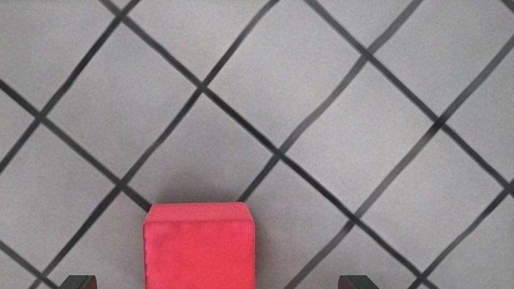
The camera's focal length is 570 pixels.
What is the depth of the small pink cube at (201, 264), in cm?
18.0
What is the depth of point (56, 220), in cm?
21.5
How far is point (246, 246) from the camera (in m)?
0.180
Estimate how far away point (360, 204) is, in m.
0.216
